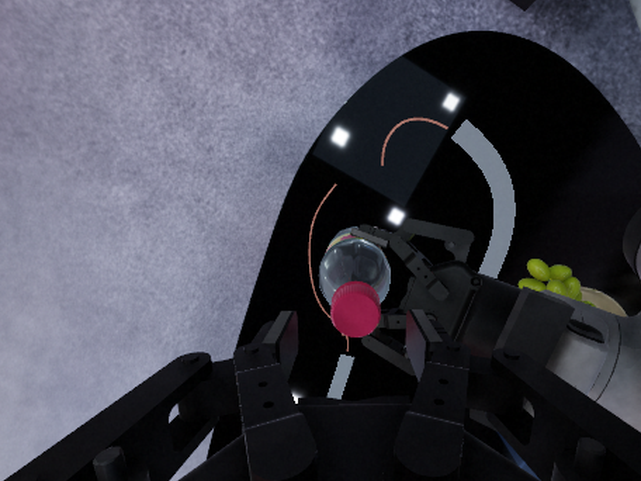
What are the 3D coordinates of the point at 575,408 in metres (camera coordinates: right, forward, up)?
(0.065, 0.068, -0.043)

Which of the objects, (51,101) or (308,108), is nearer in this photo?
(308,108)

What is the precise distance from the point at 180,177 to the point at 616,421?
0.864 metres

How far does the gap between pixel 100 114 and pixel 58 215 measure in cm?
26.4

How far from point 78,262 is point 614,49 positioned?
1352 millimetres

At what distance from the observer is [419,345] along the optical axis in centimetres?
12.1

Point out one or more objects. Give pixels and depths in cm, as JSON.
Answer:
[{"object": "bottle", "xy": [343, 258], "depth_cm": 24.0}]

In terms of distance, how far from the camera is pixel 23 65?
81.7cm

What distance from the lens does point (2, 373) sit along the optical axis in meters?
0.935

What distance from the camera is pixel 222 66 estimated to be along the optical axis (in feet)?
2.536

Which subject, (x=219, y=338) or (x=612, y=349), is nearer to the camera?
(x=612, y=349)

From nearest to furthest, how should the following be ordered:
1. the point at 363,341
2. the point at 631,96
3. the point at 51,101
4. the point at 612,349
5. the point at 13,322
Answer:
1. the point at 612,349
2. the point at 363,341
3. the point at 631,96
4. the point at 51,101
5. the point at 13,322

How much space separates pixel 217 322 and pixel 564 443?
0.871 m

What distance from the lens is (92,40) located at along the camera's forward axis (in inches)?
31.29

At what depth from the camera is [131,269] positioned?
2.816 ft

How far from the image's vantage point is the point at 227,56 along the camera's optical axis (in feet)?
2.524

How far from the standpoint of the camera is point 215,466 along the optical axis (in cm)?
6.3

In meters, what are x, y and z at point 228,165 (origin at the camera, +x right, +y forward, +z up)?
(-0.203, 0.799, 0.165)
